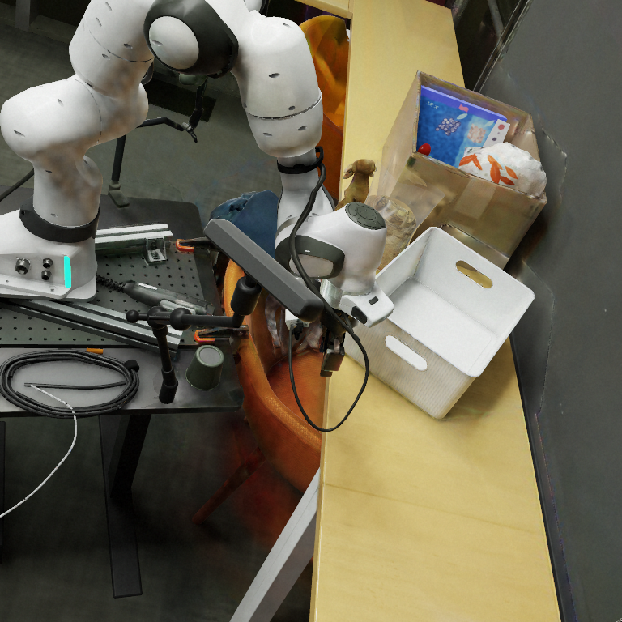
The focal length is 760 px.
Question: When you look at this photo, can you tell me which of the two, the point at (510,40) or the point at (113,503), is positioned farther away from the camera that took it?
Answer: point at (510,40)

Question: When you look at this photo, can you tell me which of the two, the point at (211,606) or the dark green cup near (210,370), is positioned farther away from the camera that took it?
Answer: point at (211,606)

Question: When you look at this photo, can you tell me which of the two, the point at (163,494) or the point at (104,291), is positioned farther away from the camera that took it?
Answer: point at (163,494)

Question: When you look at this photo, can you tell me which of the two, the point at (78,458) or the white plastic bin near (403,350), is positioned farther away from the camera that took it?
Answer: point at (78,458)

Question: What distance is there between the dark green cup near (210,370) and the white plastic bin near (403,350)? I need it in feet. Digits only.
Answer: 1.6

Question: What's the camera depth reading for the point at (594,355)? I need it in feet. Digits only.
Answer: 5.1

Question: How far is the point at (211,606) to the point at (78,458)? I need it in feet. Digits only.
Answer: 1.8

